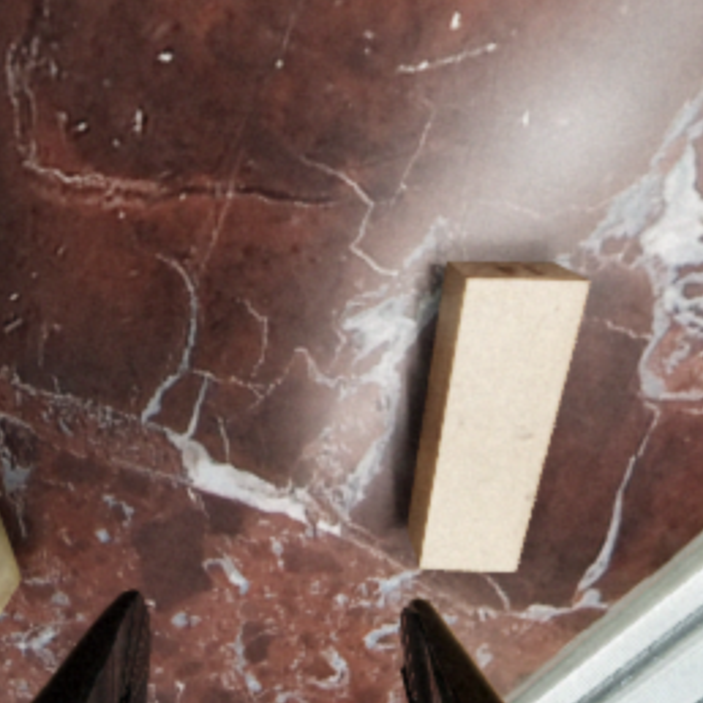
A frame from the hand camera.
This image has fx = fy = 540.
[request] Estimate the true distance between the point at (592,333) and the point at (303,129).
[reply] 0.080 m
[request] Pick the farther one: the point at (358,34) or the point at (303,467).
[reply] The point at (303,467)
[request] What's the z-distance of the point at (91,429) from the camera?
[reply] 0.128 m
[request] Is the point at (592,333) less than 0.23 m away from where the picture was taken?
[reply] Yes
